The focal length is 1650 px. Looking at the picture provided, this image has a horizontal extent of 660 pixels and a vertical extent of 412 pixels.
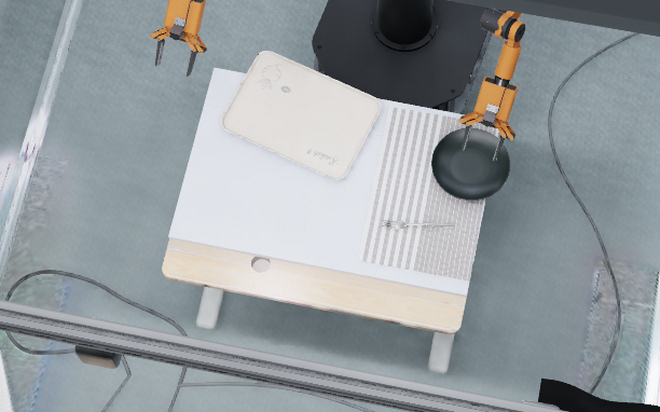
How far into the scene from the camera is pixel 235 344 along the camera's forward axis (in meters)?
4.861

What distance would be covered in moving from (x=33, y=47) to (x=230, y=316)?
1.095 m

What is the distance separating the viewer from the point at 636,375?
478.6 cm

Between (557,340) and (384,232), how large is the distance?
0.804 m

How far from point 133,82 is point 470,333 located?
132.1 cm

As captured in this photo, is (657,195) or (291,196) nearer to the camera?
(291,196)

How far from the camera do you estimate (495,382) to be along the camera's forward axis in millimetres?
4793

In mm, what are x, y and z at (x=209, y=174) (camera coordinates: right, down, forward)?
(-319, -85, 4393)

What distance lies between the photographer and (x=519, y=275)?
4906 millimetres

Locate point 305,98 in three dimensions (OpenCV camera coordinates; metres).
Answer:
(-0.065, -0.290, 4.457)

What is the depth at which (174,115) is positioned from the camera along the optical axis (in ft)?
16.819

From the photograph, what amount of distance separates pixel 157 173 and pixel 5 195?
0.467 meters

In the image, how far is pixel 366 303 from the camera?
4.273 m

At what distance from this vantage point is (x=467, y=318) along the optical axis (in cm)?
486.4

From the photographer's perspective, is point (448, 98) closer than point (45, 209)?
Yes

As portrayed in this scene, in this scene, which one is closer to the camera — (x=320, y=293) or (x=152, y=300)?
(x=320, y=293)

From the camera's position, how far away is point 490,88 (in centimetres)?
392.6
